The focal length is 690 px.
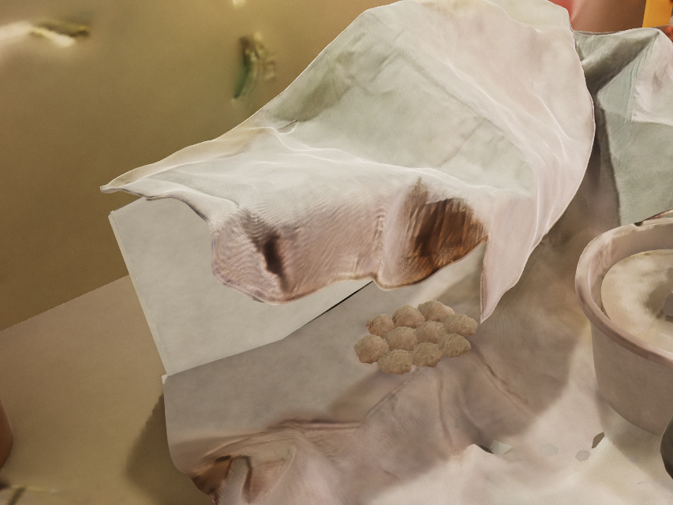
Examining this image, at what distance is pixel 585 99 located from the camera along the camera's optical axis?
3.683 ft

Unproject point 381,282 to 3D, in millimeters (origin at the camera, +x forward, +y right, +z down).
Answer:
(784, 51, 34)

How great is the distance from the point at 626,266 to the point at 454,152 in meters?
0.296

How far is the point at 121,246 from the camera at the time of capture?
818mm

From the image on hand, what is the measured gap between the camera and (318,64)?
90.0 cm

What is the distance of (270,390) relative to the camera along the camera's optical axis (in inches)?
39.59

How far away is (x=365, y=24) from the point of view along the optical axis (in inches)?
34.76

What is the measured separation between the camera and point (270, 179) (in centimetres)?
70.8

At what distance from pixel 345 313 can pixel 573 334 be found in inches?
14.03

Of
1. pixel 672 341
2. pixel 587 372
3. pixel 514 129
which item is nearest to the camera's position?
pixel 672 341

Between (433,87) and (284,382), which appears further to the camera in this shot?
(284,382)

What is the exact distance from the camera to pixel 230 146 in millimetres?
851

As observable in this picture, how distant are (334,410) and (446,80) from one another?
1.554ft

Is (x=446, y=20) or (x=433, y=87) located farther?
(x=446, y=20)

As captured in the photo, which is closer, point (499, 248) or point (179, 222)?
point (499, 248)

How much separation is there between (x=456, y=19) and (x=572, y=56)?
242mm

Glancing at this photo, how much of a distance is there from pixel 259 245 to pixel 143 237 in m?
0.251

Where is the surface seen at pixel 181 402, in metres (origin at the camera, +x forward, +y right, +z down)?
(0.999, -0.224, 0.216)

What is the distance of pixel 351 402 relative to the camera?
974 millimetres

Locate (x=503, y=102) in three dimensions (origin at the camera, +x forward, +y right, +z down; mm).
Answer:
(962, 235, -210)

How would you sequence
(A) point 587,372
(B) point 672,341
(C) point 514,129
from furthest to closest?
(A) point 587,372 > (C) point 514,129 > (B) point 672,341

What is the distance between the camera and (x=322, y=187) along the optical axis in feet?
2.329

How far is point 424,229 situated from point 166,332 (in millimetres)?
423
